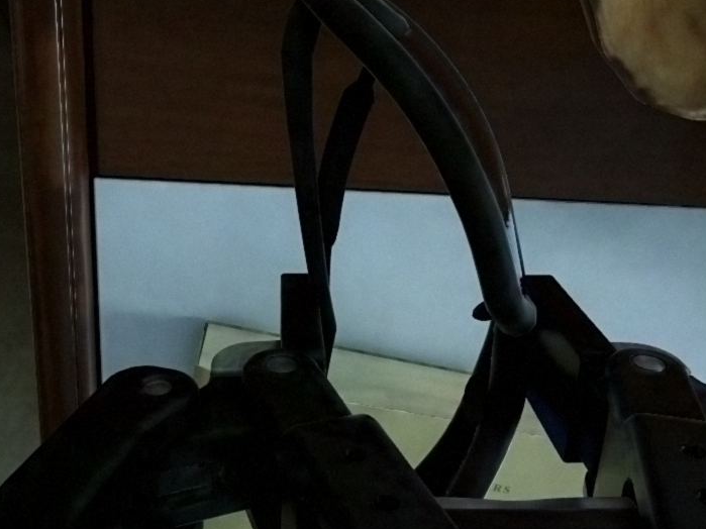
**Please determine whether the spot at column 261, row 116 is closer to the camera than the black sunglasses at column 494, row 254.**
No

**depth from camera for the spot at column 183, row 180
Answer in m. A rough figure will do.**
Roughly 0.23 metres

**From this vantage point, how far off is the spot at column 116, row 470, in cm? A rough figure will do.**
Roughly 10 centimetres

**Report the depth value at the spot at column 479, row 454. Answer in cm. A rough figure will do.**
Roughly 15 centimetres

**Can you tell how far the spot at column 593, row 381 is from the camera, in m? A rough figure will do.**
Roughly 0.13 metres

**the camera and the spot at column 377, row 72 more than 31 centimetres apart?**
No

